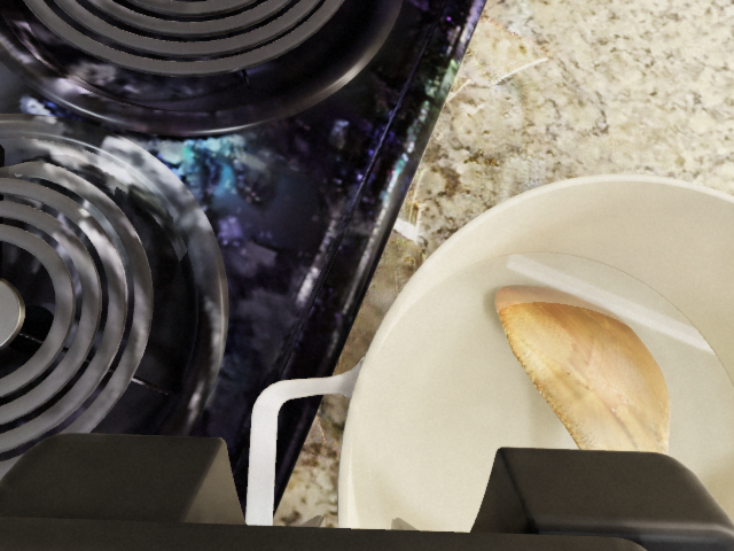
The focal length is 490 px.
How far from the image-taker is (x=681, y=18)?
37.5 cm

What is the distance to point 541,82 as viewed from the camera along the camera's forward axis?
349mm

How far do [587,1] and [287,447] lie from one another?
0.377 metres

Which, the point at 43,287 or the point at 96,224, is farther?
the point at 43,287

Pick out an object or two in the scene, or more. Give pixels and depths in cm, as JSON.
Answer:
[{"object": "wooden spoon", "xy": [575, 381], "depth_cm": 23.1}]

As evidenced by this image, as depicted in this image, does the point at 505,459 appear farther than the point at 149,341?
No

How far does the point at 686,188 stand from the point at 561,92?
0.549ft

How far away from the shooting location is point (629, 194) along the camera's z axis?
0.714ft

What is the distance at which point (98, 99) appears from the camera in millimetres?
247

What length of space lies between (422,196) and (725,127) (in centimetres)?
23.2

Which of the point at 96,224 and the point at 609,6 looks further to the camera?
the point at 609,6

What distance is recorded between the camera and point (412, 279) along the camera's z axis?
0.607ft

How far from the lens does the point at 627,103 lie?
1.154ft

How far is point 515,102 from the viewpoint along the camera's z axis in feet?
1.123

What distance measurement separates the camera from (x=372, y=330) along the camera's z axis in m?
0.294

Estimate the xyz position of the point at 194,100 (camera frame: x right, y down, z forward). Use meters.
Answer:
(-0.096, -0.098, 0.276)

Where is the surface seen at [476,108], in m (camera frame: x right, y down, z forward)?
(0.075, -0.114, 0.338)

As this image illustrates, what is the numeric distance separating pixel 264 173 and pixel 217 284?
0.200ft
